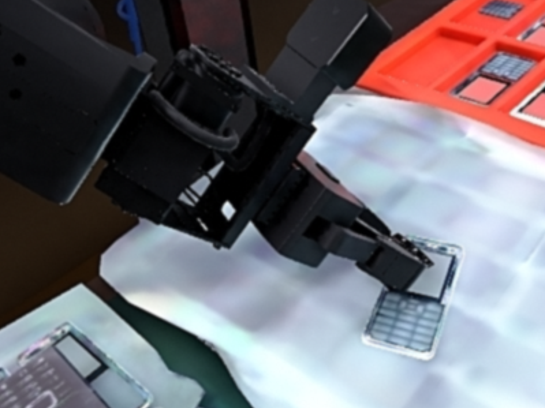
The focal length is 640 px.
I want to know how far the phone housing seen at 544,109 is from the camera. Use inches.
Answer:
28.7 in.
Pixel 32,33 nearer to the lens than pixel 239,369?
Answer:
Yep.
If I drew a straight line from the phone housing seen at 544,109 to pixel 239,369, how long would it be? Use inches.
Answer:
18.6 in.
Which is closer to where the photo was taken from, pixel 480,127 or pixel 497,400?
Answer:
Pixel 497,400.
